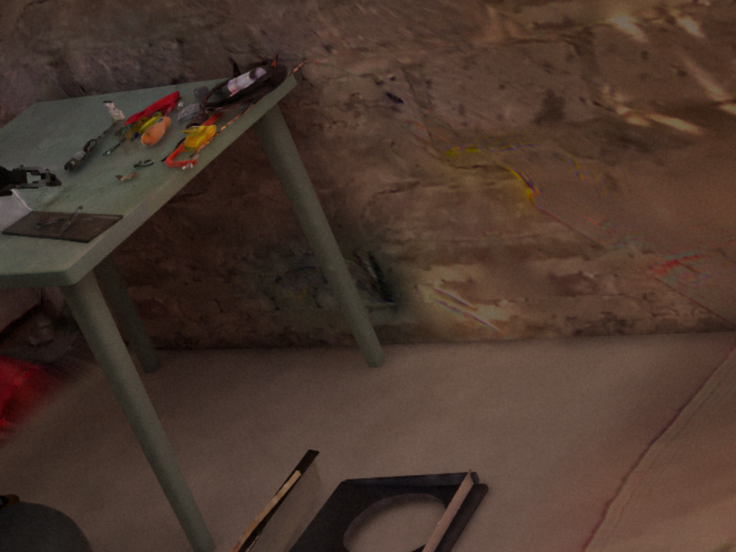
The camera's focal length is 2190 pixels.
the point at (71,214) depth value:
4.3 meters.
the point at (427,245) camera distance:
4.7 meters.
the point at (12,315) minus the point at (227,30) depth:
0.8 meters.
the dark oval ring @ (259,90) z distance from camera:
4.5 meters.
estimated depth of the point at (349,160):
4.7 meters.
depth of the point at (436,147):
4.6 meters.
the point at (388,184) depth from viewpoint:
4.7 meters.
